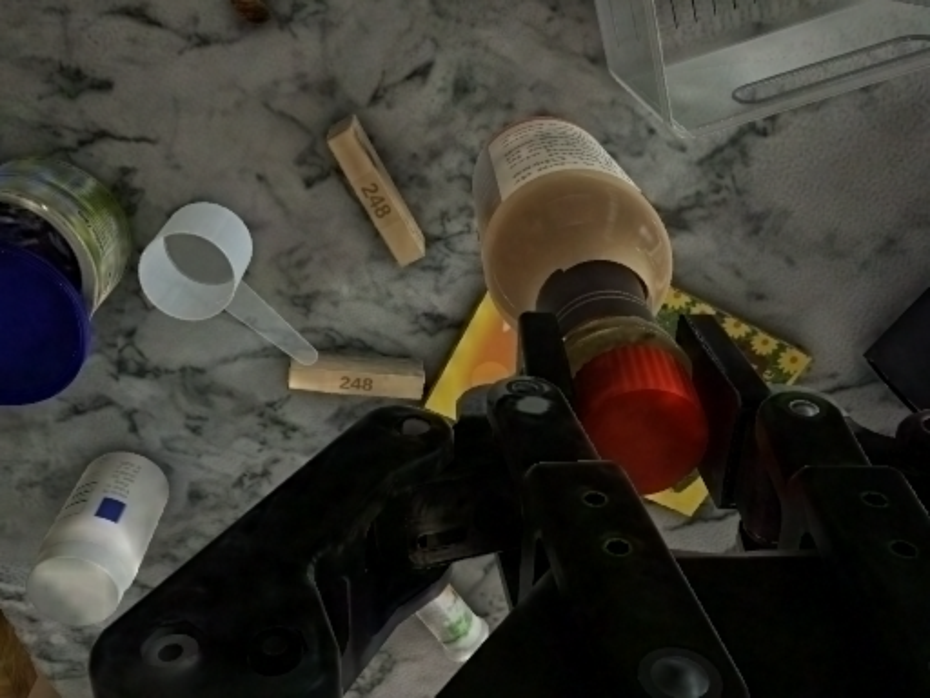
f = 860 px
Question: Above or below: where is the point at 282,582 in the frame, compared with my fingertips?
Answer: below

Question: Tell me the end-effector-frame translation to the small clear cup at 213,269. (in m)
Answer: 0.161 m to the left; 0.083 m down; 0.290 m forward

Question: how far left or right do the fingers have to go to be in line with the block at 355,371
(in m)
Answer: 0.085 m to the left

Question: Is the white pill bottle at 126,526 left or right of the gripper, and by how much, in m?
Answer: 0.209 m to the left

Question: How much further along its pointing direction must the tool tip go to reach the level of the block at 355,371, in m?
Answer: 0.272 m

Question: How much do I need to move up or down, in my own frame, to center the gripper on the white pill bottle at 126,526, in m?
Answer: 0.209 m down

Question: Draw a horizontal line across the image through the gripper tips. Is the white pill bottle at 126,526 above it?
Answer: no

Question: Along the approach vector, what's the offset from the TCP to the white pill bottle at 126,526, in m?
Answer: 0.231 m

